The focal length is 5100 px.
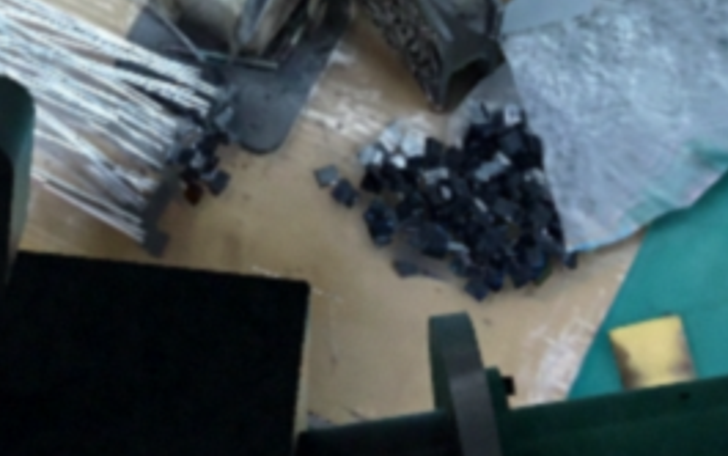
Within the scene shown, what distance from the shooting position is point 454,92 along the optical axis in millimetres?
2958

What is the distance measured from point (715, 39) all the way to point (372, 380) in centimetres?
27.6

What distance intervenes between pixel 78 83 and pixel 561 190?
0.287 metres

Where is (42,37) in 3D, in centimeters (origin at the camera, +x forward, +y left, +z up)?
(296.2, 18.7, 11.1)

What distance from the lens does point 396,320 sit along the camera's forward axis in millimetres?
2916

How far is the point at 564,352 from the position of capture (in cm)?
291.2

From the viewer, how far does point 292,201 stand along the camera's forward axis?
2.935 meters

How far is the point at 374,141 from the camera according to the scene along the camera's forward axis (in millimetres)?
2948

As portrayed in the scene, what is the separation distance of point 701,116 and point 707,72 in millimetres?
26

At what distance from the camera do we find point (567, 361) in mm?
2911

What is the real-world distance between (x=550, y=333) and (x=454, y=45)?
17.7 cm

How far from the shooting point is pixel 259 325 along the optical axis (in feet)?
6.629

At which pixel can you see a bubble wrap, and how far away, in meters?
(657,15), 2.916 meters

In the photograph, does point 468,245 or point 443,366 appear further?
point 468,245

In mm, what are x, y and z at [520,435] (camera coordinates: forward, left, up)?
(2071, -63, -84)

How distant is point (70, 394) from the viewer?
2.011 metres
